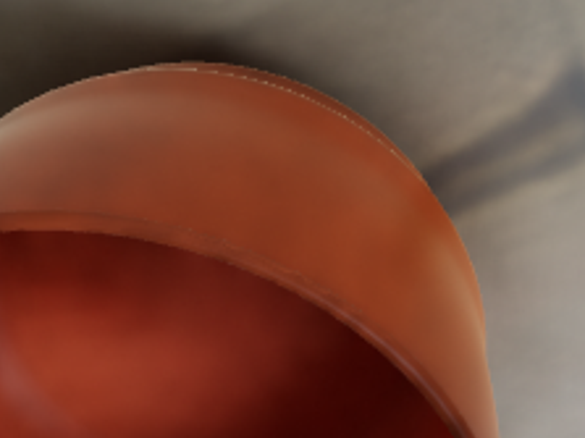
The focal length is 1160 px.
<question>Does the point at (334,45) lie farther from the camera than the point at (413,316)? (yes/no)</question>
<answer>Yes.</answer>
<question>Of the point at (51,384) and the point at (452,413), which lies nearer to the camera? Tell me briefly.</question>
<answer>The point at (452,413) is the nearer one.</answer>
<question>What distance is the point at (342,119) from the camera at? Tell me briefly.</question>
<answer>The camera is 128 millimeters from the point at (342,119).</answer>
<question>Which one is more in the foreground, the point at (497,213) or the point at (32,116)? Tell me briefly.</question>
<answer>I'd say the point at (32,116).</answer>
<question>Judging from the image, how far is the point at (334,45) from the point at (342,119)? Tell me briefly.</question>
<answer>That's roughly 14 millimeters.</answer>
